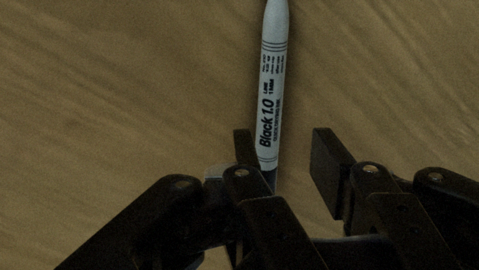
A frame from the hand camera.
Input: camera to the pen at 267,79 distance pls
Don't use digits.
Output: eighteen centimetres
Input: How far ahead of your fingertips is the surface at 269,135, counting only the way the gripper faces? Don't use digits.
Output: two centimetres
Input: How far are the tips of the gripper jaws from the surface at 274,72? Don't use digits.
Output: three centimetres
